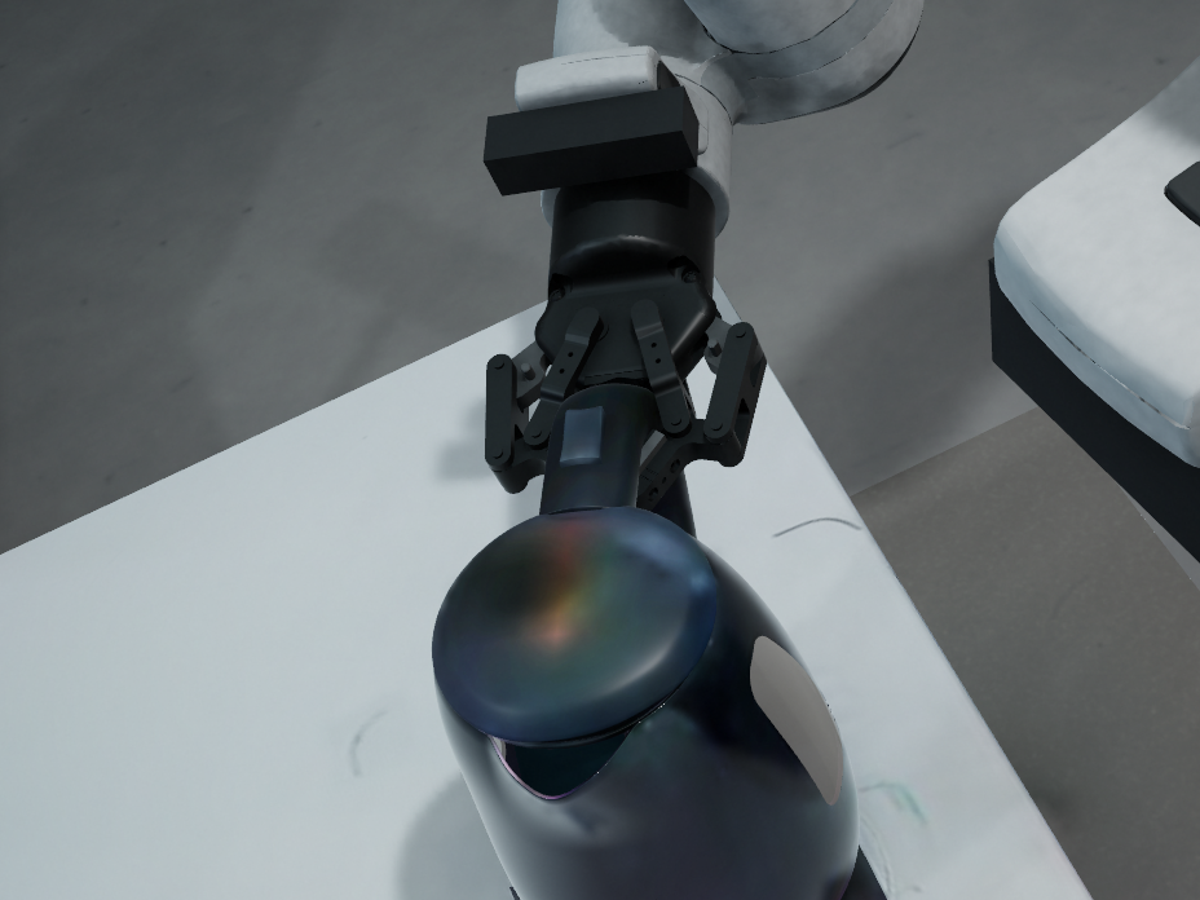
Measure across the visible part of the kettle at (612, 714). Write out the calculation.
Real size ≈ 14.3 cm
Endpoints: (471, 795), (779, 620)
Apparent size = √((779 - 471)² + (795 - 620)²) = 354 px
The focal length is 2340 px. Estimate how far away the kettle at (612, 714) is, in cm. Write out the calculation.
Depth = focal length × real size / apparent size = 2340 × 14.3 / 354 = 94.5 cm
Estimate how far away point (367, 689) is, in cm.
121.7
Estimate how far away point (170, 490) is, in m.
1.37
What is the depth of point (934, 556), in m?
2.19
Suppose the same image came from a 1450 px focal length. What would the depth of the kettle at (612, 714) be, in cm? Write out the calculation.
Depth = focal length × real size / apparent size = 1450 × 14.3 / 354 = 58.6 cm
